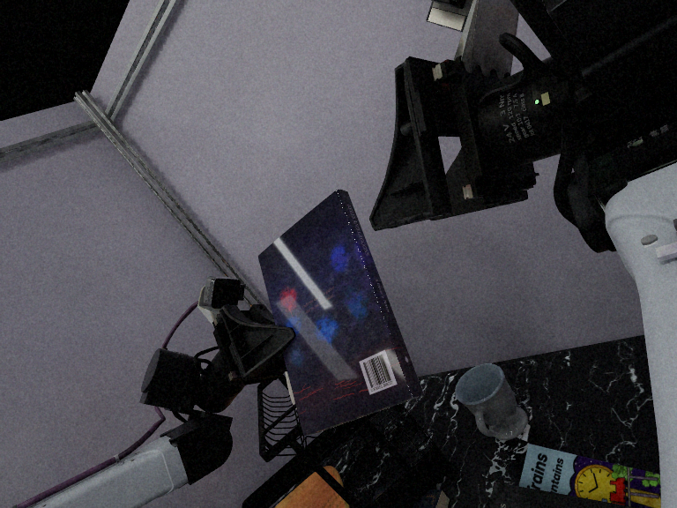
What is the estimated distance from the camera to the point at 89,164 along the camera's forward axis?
0.93 m

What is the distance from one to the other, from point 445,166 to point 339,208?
13.04 inches

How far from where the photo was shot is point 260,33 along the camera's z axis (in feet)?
2.29

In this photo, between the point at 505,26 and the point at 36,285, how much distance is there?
2.946 feet

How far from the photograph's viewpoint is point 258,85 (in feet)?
2.47

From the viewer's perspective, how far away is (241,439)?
943mm

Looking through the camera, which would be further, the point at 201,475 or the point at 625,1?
the point at 201,475

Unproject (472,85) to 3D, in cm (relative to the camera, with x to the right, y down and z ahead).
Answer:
(8.6, -10.8, 25.6)

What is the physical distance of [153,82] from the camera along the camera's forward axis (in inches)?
34.13

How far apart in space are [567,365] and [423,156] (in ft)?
2.02

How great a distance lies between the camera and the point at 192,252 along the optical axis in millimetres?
1028

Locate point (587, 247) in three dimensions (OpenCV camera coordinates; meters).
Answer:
(0.399, -0.011, 0.639)

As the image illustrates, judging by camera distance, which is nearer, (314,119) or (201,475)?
(201,475)

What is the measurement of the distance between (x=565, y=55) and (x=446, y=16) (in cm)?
12.3

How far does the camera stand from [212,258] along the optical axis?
3.427ft

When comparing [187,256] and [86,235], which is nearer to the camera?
[86,235]

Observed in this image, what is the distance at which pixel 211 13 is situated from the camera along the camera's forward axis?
28.40 inches
